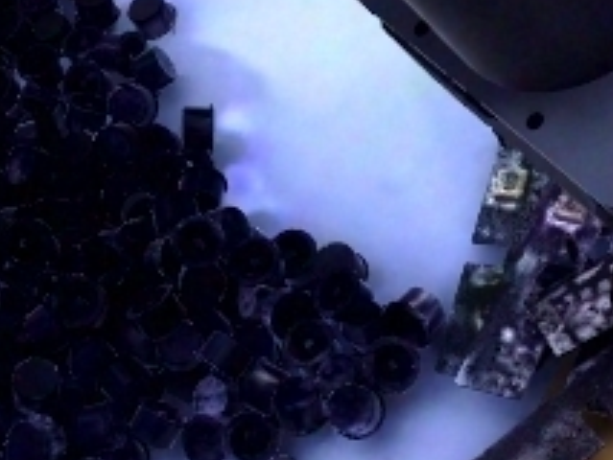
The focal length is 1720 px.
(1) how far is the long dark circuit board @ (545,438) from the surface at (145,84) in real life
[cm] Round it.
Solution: Approximately 25cm.
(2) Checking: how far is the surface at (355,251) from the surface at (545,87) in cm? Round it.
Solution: Approximately 31cm.
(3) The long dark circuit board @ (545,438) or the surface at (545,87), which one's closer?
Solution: The surface at (545,87).
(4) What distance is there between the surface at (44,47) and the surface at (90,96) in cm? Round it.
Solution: Approximately 5cm.
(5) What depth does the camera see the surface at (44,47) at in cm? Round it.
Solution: Approximately 77cm.
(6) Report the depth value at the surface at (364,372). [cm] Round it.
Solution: Approximately 60cm.
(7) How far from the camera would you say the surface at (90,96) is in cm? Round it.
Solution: Approximately 73cm.
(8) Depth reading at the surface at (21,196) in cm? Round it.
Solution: Approximately 69cm.
